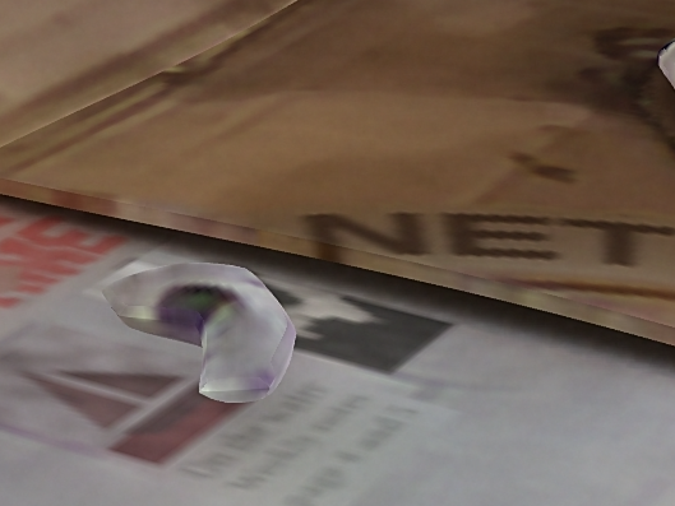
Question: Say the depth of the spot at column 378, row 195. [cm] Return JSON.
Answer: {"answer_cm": 33.9}

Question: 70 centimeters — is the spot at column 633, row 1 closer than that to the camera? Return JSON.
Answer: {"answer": true}

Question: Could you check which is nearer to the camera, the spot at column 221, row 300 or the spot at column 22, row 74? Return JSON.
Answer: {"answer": "spot at column 221, row 300"}

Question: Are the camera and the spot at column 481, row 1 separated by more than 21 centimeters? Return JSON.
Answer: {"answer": true}

